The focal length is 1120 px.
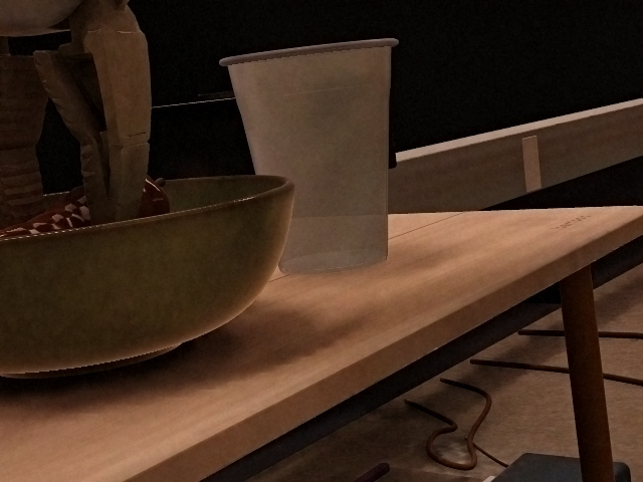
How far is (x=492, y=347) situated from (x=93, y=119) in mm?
1821

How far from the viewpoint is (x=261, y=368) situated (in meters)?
0.437

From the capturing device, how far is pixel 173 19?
1.520 metres

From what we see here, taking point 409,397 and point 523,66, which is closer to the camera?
point 409,397

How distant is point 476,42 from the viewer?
7.224ft

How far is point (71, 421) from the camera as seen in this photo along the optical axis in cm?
39.3

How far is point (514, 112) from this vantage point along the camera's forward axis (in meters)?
2.331

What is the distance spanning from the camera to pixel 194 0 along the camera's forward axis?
155.4 centimetres

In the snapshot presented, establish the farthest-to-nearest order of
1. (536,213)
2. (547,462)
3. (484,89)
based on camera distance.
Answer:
(484,89) → (547,462) → (536,213)

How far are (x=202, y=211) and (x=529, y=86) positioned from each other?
6.736ft

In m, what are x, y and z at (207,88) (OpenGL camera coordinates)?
(-0.160, 0.213, -1.574)

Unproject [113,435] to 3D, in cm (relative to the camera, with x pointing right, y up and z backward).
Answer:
(-6.9, -6.4, -37.0)

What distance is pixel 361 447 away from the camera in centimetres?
171.8

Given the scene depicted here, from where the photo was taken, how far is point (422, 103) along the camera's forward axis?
2036 millimetres

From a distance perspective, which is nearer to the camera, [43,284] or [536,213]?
[43,284]

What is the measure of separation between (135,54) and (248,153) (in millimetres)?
816

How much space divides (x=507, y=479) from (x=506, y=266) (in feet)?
2.596
